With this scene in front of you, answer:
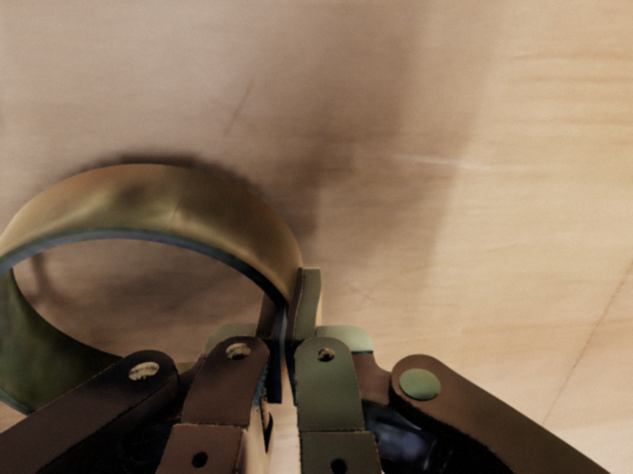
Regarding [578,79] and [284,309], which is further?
[578,79]

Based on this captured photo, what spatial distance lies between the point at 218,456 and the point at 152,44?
0.100 metres

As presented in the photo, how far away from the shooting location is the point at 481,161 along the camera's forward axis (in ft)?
0.517

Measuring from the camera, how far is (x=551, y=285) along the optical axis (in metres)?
0.201

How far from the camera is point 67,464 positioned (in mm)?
78

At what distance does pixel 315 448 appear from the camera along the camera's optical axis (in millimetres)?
71

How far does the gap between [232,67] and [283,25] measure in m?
0.018

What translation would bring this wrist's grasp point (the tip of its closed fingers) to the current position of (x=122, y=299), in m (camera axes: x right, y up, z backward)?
(-0.062, -0.005, -0.020)

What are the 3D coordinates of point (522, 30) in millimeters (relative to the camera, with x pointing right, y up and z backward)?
(60, 60, -134)

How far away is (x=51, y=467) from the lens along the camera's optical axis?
76mm

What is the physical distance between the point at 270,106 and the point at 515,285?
0.131 m

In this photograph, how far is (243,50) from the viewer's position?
12.4 centimetres

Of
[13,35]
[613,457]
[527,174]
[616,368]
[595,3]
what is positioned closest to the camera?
[13,35]

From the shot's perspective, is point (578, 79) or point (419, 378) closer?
point (419, 378)

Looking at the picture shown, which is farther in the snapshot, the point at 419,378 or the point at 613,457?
the point at 613,457

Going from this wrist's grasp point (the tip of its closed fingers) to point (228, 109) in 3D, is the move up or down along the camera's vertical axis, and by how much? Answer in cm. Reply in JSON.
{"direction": "up", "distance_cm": 5.4}

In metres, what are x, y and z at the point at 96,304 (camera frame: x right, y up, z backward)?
(-0.077, -0.024, -0.162)

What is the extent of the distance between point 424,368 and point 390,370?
0.125m

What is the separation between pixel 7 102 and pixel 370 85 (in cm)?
9.8

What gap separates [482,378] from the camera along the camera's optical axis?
232mm

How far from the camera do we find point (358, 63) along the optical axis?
5.16 inches

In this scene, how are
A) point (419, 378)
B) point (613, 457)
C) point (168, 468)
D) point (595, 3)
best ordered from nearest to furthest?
point (168, 468) < point (419, 378) < point (595, 3) < point (613, 457)

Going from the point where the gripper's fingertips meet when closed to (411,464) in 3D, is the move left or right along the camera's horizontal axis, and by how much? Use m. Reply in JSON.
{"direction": "right", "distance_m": 0.027}

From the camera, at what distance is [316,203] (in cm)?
15.5

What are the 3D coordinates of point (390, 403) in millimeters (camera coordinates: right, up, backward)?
(15, -33, -92)

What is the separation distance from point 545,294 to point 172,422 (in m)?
0.172

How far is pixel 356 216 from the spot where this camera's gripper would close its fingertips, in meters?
0.037
